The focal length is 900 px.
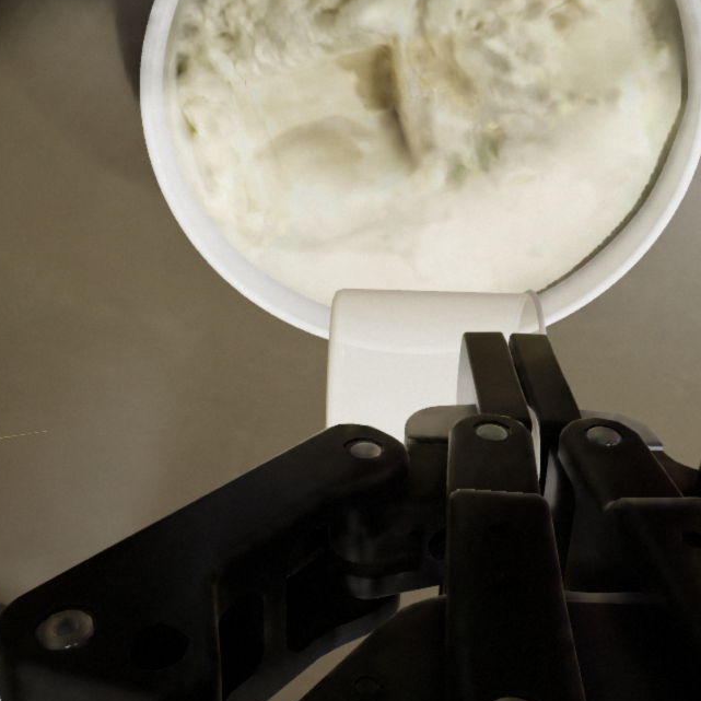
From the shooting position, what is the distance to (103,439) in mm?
439

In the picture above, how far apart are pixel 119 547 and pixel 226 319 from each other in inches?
11.52

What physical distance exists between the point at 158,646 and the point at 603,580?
54 mm

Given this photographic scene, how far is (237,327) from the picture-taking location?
39.4 centimetres

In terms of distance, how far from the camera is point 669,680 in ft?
0.295

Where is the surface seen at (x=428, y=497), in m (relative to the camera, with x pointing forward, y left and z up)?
(0.124, -0.011, -0.020)

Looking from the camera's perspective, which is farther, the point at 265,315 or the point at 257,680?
the point at 265,315

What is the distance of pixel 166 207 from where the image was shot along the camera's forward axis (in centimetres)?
36.0

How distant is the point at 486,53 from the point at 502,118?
0.022 m

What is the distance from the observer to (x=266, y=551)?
0.107 metres

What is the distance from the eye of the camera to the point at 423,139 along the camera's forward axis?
0.906 feet

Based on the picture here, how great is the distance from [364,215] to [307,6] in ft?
0.233

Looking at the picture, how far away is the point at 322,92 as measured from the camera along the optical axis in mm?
282

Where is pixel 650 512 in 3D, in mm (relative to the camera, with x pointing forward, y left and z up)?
(104, -34, -18)

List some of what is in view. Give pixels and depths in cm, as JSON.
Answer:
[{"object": "white bowl", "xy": [672, 197], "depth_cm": 27.0}]

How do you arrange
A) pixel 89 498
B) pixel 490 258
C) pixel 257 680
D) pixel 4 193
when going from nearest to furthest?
pixel 257 680 → pixel 490 258 → pixel 4 193 → pixel 89 498

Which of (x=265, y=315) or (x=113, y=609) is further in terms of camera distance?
(x=265, y=315)

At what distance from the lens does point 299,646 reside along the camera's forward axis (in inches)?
4.76
